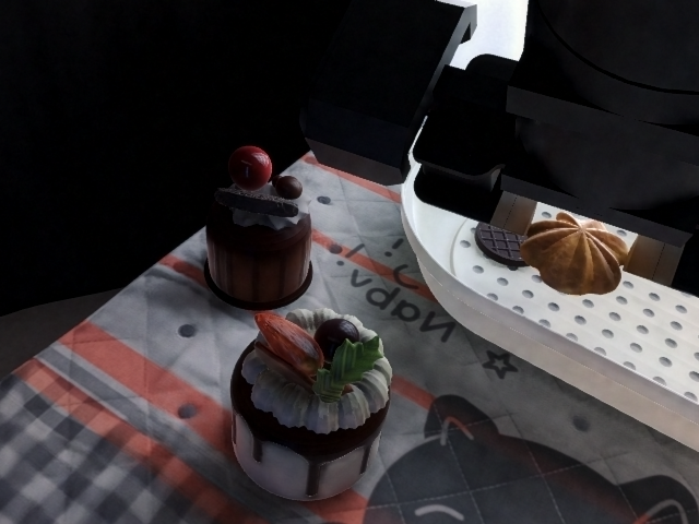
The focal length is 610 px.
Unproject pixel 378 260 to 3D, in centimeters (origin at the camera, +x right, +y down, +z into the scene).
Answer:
(1.8, -0.1, 36.6)

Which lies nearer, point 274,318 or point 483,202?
point 483,202

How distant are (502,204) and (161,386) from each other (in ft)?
0.60

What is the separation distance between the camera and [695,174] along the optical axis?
0.437 feet

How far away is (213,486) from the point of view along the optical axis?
0.26 metres

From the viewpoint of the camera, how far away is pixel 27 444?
260 millimetres

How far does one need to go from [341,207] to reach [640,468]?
22.6 cm

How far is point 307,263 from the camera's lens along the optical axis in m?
0.33

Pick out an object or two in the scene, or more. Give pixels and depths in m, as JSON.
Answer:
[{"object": "strawberry topped cake", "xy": [306, 449], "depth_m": 0.226}, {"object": "cherry topped chocolate cake", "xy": [261, 258], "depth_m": 0.303}, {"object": "flower shaped brown cookie", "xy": [599, 260], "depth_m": 0.238}]

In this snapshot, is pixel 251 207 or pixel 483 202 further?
pixel 251 207

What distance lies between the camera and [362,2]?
192mm

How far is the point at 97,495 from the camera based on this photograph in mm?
247

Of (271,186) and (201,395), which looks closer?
(201,395)

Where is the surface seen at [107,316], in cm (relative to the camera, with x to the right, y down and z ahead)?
(-12.6, 2.8, 31.4)

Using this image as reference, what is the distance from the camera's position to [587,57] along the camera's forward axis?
10.8cm

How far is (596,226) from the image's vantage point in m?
0.25

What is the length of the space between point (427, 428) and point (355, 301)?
85 mm

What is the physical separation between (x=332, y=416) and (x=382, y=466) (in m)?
0.06
